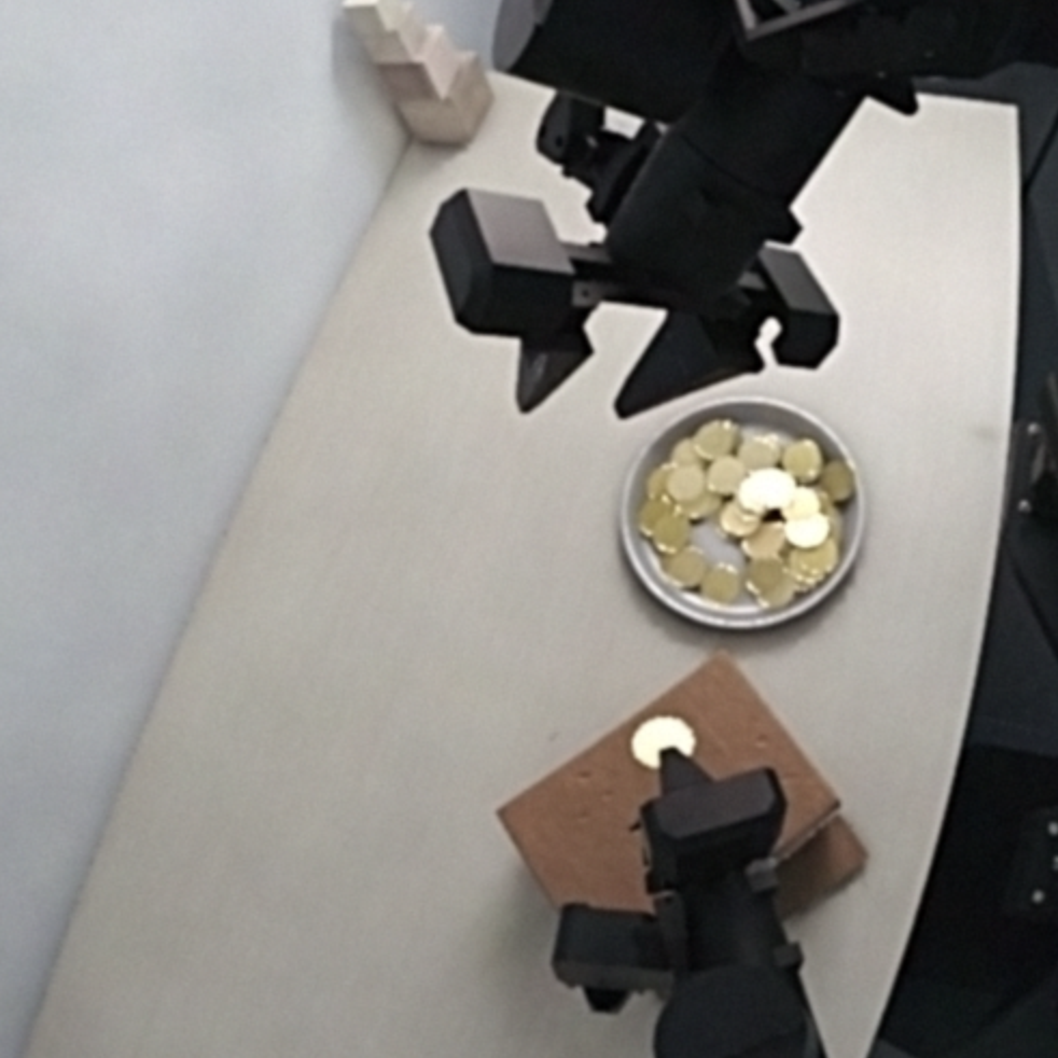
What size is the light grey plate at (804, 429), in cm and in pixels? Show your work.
True size ≈ 20.4 cm
Edges: (620, 512), (864, 512)
Size in the image = 864 - 620 = 244 px
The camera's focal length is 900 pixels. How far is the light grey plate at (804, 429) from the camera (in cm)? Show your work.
Depth = focal length * true size / size in the image = 900 * 20.4 / 244 = 75.2 cm
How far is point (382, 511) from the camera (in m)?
0.834
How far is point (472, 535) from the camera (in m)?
0.794
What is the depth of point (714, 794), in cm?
34.6
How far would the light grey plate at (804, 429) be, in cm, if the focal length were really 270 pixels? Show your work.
Depth = focal length * true size / size in the image = 270 * 20.4 / 244 = 22.6 cm
